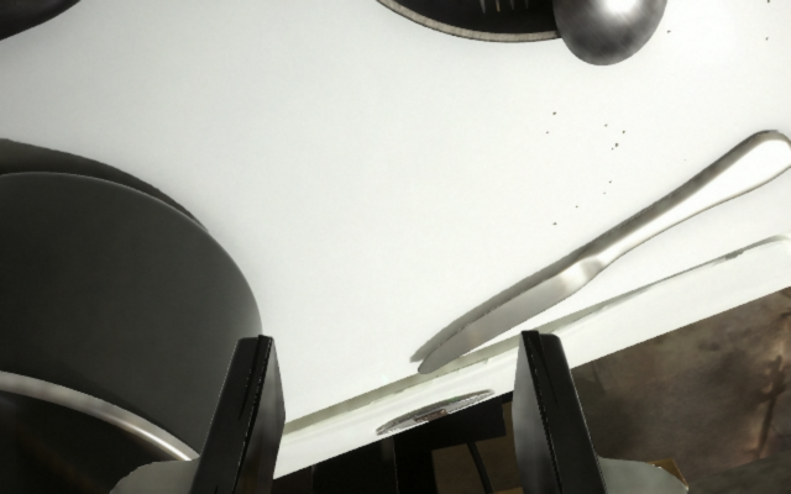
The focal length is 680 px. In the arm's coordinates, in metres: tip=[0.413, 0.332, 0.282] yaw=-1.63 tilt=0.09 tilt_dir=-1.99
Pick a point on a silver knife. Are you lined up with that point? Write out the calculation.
Silver knife: at (734, 169)
Going straight down, the gripper lands at: (357, 42)
Error right in the image ≈ 0.183 m
Error up in the image ≈ -0.067 m
Image right, in the arm's axes = (cos(yaw), sin(yaw)) = (cos(-1.63), sin(-1.63)) = (-0.059, -0.998)
Image up, in the arm's axes = (-sin(yaw), cos(yaw)) = (0.998, -0.059)
Move = error right * image right + error up * image up = 0.183 * (-0.059, -0.998) + (-0.067) * (0.998, -0.059) = (-0.078, -0.179) m
Target = tip + move = (0.413, 0.332) + (-0.078, -0.179) = (0.335, 0.153) m
Length of the move = sqrt((-0.078)^2 + (-0.179)^2) = 0.195 m
Lined up (within 0.02 m)? 0.195 >= 0.02, so no
